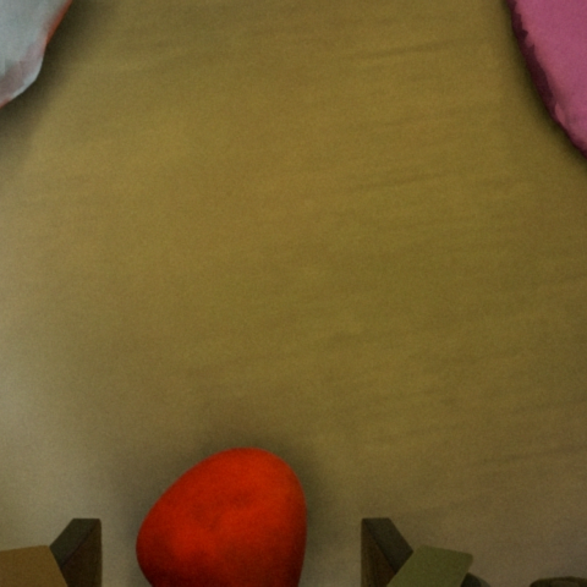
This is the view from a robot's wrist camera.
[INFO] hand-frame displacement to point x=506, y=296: right by 7.9 centimetres / up by 6.5 centimetres / forward by 2.3 centimetres
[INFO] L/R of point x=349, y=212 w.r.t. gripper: right
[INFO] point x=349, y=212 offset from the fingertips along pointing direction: 2.3 centimetres
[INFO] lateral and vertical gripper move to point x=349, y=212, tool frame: right by 3.3 centimetres / up by 8.9 centimetres
